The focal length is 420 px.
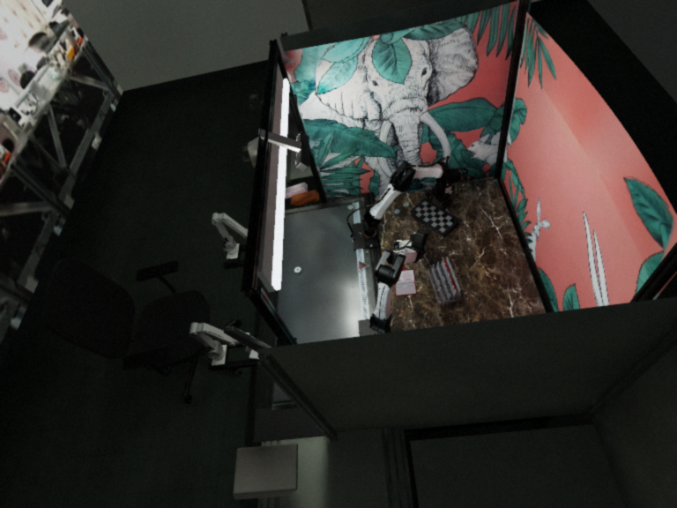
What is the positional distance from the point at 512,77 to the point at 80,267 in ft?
7.916

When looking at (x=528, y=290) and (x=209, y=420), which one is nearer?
(x=528, y=290)

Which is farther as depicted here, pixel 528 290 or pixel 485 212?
pixel 485 212

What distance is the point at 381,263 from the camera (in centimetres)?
174.0

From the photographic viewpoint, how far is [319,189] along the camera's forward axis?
2451mm

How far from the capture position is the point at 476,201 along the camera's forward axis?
233.0 cm

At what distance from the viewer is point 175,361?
2.439 meters

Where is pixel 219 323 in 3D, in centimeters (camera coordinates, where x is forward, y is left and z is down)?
(310.2, 87.6, 51.1)

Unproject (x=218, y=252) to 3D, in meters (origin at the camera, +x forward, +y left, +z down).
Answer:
(3.508, 1.005, -0.011)

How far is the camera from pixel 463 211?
2.309m

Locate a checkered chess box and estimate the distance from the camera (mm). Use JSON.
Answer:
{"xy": [425, 207], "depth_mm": 2326}

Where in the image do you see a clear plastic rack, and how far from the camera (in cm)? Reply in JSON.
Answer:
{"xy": [443, 280], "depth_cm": 201.8}

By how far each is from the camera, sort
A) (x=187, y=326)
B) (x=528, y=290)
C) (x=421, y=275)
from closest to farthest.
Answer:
(x=528, y=290) → (x=421, y=275) → (x=187, y=326)

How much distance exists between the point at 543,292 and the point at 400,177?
86.9 centimetres

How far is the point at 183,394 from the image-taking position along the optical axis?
2.725 meters

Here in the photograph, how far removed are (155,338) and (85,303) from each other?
0.458 metres

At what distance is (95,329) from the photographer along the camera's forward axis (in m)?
2.259

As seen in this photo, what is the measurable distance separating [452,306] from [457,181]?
2.235 ft

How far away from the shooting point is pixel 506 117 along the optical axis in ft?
6.871
